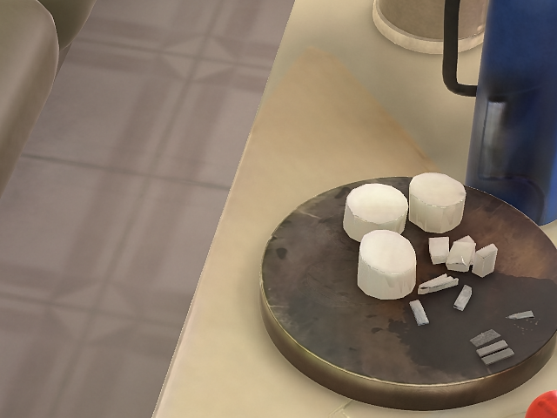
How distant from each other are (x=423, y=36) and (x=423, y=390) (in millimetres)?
606

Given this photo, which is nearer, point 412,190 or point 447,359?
point 447,359

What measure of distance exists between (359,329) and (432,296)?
0.09 m

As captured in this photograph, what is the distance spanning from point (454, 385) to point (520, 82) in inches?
13.07

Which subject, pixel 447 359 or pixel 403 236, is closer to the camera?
pixel 447 359

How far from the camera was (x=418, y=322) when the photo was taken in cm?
200.5

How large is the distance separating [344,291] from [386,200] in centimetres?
11.6

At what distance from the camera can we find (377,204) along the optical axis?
208.7 centimetres

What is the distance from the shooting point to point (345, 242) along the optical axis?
6.877ft

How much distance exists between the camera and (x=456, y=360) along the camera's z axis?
196.8cm

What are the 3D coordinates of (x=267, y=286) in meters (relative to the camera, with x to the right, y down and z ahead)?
(-0.011, 0.079, 2.042)

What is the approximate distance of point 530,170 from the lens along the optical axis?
6.973ft

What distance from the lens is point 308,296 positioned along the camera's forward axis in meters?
2.03

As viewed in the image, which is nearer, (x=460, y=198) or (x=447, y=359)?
(x=447, y=359)

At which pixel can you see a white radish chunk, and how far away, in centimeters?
(462, 252), 206.5 centimeters

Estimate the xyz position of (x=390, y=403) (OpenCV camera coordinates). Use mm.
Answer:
(110, 192, 1961)

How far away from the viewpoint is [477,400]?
1970 millimetres

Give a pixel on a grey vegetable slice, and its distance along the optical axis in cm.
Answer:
[499, 356], 197.1 cm

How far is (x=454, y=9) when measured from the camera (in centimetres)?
207.6
